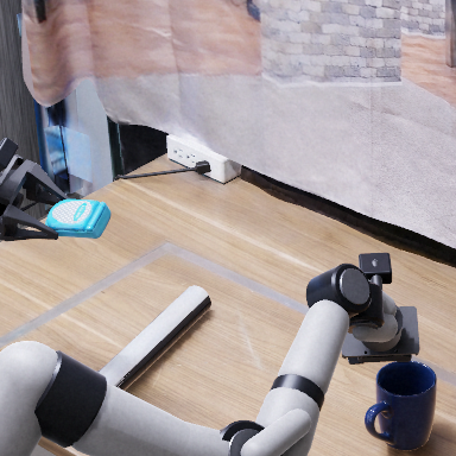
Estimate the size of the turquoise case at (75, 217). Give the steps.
Physical size: about 8.6 cm
Endpoints: (47, 216), (109, 220)
Size in the image = sqrt((109 - 47)^2 + (220 - 216)^2) = 62 px
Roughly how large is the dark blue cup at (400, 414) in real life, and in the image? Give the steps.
Physical size: about 12.5 cm
Endpoints: (391, 447), (415, 361)
Size in the image = sqrt((415 - 391)^2 + (447 - 361)^2) = 89 px
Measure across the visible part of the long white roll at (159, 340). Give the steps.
Physical size: about 4.6 cm
Endpoints: (146, 326), (167, 349)
Size in the image = sqrt((167 - 146)^2 + (349 - 326)^2) = 31 px
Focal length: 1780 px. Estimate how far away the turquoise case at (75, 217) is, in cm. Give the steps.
Distance from the camera = focal length * physical size / size in the image = 1780 * 8.6 / 62 = 246.9 cm
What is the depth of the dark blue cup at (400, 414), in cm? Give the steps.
Distance from the camera = focal length * physical size / size in the image = 1780 * 12.5 / 89 = 250.0 cm
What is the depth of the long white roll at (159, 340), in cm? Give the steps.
Distance from the camera = focal length * physical size / size in the image = 1780 * 4.6 / 31 = 264.1 cm
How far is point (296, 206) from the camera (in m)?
3.028
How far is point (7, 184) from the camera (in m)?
2.409
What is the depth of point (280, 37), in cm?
285.0
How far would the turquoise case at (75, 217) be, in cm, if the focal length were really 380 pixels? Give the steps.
Distance from the camera = focal length * physical size / size in the image = 380 * 8.6 / 62 = 52.7 cm
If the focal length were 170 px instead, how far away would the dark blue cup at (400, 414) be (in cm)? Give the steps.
Distance from the camera = focal length * physical size / size in the image = 170 * 12.5 / 89 = 23.9 cm
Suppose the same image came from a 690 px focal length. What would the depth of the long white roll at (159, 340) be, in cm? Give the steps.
Distance from the camera = focal length * physical size / size in the image = 690 * 4.6 / 31 = 102.4 cm
